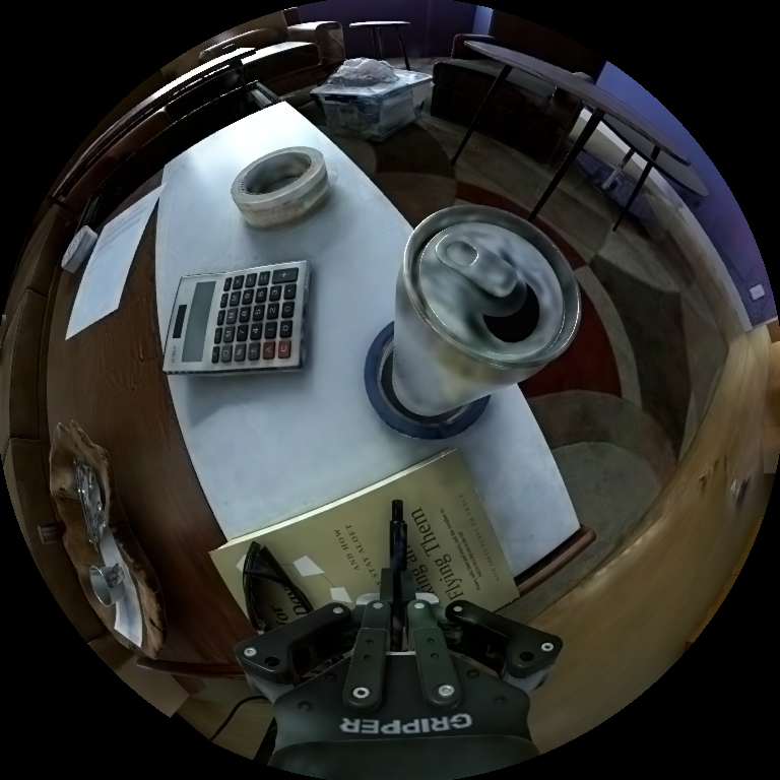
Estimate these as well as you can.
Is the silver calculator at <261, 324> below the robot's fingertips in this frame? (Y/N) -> N.
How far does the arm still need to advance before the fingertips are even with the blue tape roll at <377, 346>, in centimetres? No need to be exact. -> 3 centimetres.
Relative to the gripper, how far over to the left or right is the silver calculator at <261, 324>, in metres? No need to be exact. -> Left by 0.11 metres.
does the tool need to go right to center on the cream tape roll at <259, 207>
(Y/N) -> N.
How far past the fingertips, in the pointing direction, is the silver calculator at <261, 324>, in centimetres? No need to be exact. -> 4 centimetres.
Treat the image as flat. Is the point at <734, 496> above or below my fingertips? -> Above.
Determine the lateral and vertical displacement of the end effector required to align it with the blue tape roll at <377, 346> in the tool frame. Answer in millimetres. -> Left by 13 millimetres / up by 157 millimetres.
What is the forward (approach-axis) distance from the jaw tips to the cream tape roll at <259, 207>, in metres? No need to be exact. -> 0.03 metres.
